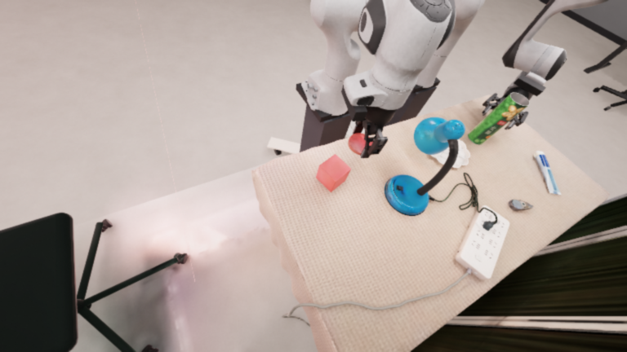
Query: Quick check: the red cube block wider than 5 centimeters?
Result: Yes
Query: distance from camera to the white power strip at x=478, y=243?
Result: ~67.0 centimeters
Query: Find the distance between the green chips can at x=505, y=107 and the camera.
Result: ~79.7 centimeters
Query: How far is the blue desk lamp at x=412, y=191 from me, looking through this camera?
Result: ~73.4 centimeters
